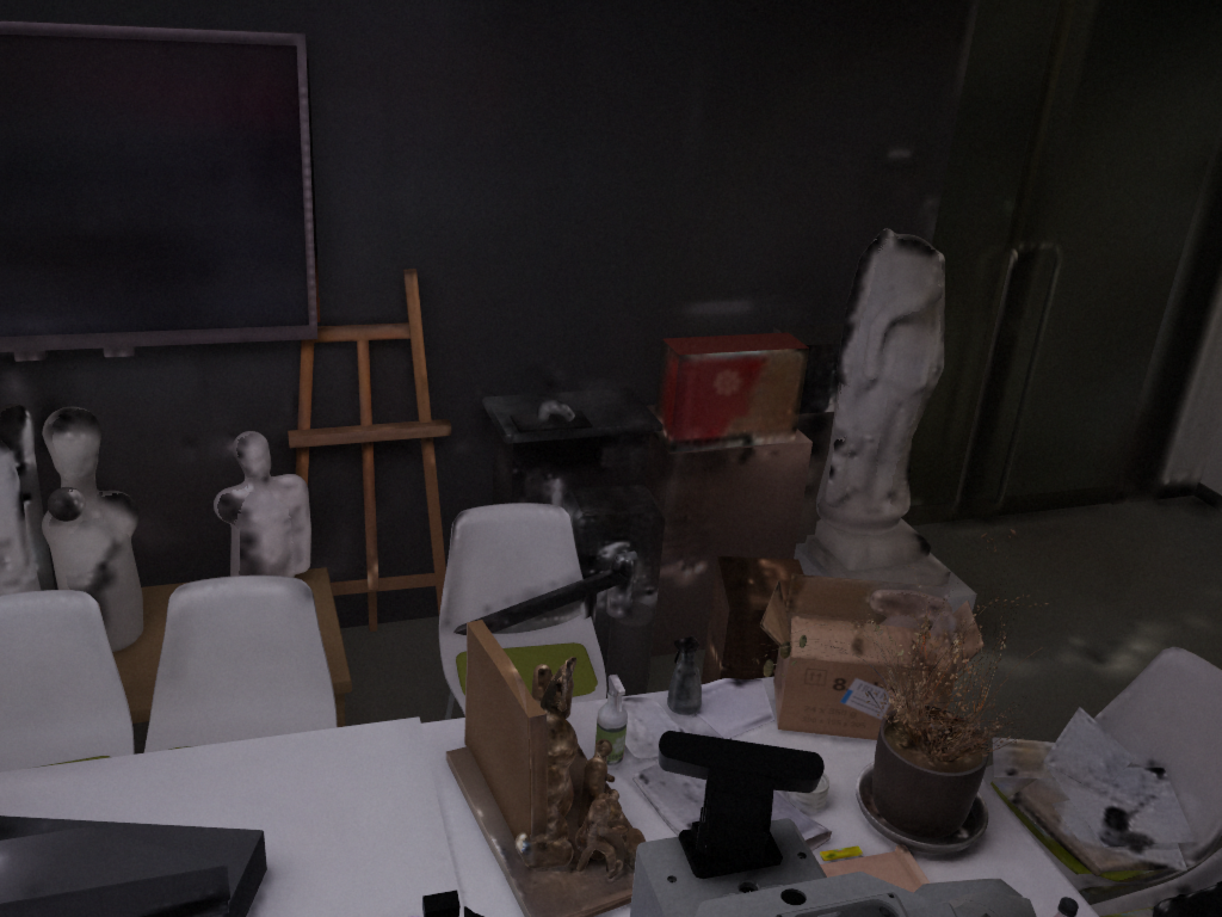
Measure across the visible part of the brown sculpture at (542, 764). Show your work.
Real size ≈ 33.5 cm
Endpoints: (464, 797), (605, 739)
Apparent size = √((605 − 464)² + (797 − 739)²) = 152 px
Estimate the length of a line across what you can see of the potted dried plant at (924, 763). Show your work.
Real size ≈ 40.6 cm
Endpoints: (911, 835), (947, 649)
Apparent size = √((947 − 911)² + (835 − 649)²) = 189 px
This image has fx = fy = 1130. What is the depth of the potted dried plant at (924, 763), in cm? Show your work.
Distance from the camera = focal length × real size / apparent size = 1130 × 40.6 / 189 = 242.7 cm
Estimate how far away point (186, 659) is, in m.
2.959
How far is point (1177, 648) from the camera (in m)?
2.977
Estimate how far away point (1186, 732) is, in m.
2.923
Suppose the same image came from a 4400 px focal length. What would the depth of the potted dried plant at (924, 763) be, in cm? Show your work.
Distance from the camera = focal length × real size / apparent size = 4400 × 40.6 / 189 = 945.2 cm
